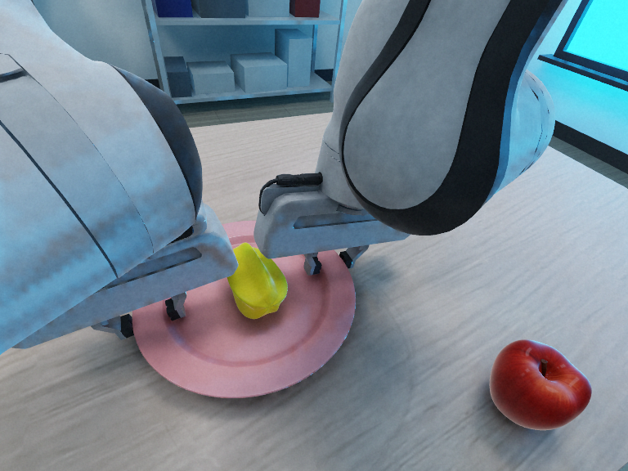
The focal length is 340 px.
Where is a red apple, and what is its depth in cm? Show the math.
Pixel: (536, 369)
Endpoints: (507, 417), (565, 356)
Size in pixels = √((565 - 507)² + (417 - 356)²) = 84 px
True size ≈ 7.6 cm
Distance = focal length · true size / size in pixels = 340 · 7.6 / 84 = 30.8 cm
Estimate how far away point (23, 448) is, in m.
0.280
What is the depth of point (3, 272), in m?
0.113
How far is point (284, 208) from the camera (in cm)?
31.8
